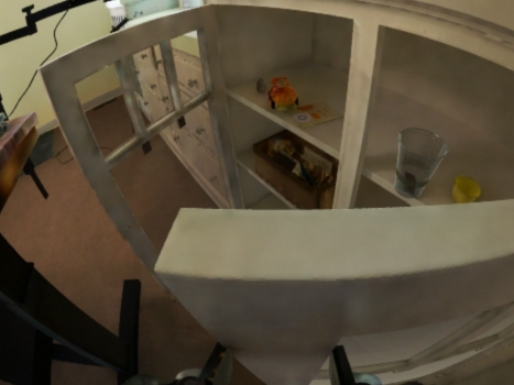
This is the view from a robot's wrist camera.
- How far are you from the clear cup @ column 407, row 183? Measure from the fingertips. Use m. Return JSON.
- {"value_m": 0.380}
